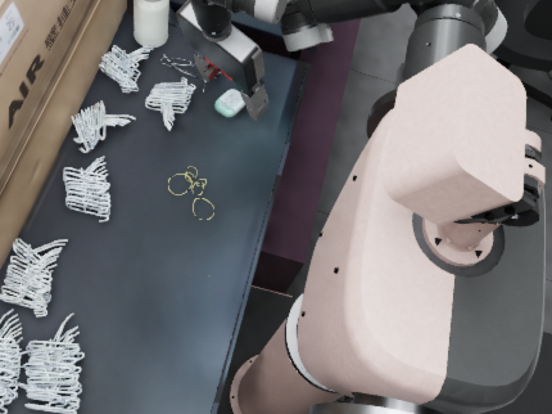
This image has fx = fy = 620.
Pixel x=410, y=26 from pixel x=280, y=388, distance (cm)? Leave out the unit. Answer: 176.0
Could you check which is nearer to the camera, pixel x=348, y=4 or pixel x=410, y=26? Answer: pixel x=348, y=4
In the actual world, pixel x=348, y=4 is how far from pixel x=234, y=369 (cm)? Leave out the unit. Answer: 95.7
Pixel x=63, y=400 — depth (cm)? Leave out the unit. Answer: 96.5
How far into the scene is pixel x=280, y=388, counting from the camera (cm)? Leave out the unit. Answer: 108.2
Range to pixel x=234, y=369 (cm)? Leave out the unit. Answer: 152.5
